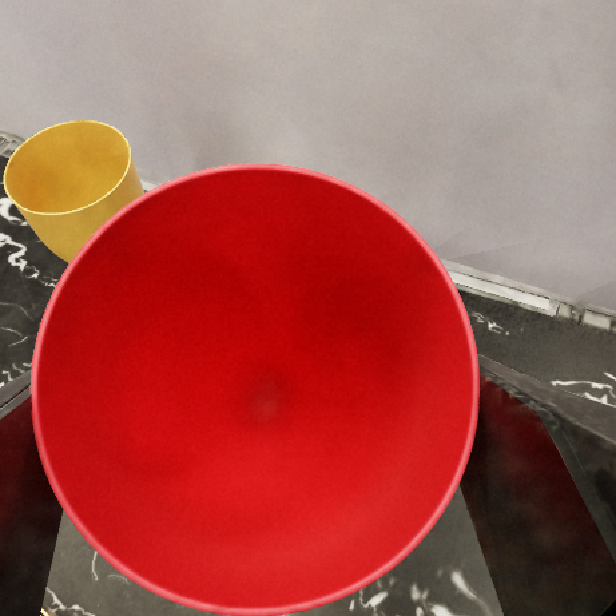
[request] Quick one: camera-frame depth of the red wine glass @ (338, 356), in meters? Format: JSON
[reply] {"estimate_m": 0.200}
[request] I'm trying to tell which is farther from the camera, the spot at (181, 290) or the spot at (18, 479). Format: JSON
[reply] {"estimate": "spot at (181, 290)"}
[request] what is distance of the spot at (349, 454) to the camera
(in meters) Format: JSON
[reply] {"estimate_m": 0.186}
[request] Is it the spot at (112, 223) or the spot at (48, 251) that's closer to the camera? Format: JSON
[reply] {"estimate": "spot at (112, 223)"}
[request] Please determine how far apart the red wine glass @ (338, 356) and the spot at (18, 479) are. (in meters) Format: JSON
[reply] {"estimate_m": 0.109}
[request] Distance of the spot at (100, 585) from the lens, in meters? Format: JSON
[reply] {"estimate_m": 0.430}
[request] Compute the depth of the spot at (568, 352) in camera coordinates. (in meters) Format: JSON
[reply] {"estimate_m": 0.505}
